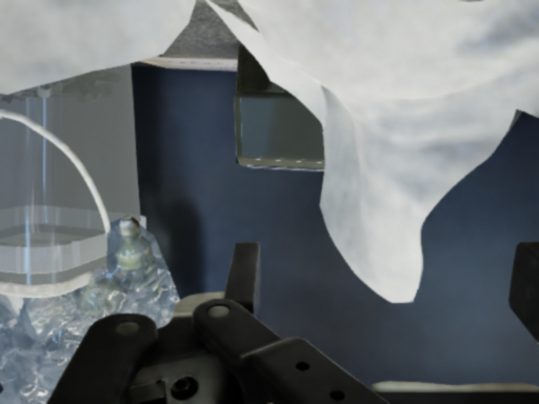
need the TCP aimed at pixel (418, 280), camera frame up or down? To face pixel (418, 280) head-on, the arm should shift in its camera frame down.
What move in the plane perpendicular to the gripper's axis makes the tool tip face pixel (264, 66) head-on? The in-plane displacement between the gripper axis and pixel (264, 66) amounts to 3.7 cm left and 5.0 cm up.
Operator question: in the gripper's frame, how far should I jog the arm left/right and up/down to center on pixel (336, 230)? To line the gripper up with pixel (336, 230) in its own frame, it should move 0.7 cm left and 1.6 cm down.
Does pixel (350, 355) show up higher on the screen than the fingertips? No.
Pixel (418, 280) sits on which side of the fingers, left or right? With the gripper as reference, pixel (418, 280) sits to the right.
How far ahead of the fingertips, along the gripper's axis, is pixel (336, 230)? Ignoring sideways offset, pixel (336, 230) is ahead of the fingertips along the gripper's axis by 5.8 cm.
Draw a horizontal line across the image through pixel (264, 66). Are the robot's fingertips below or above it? The robot's fingertips appear below pixel (264, 66) in the image.
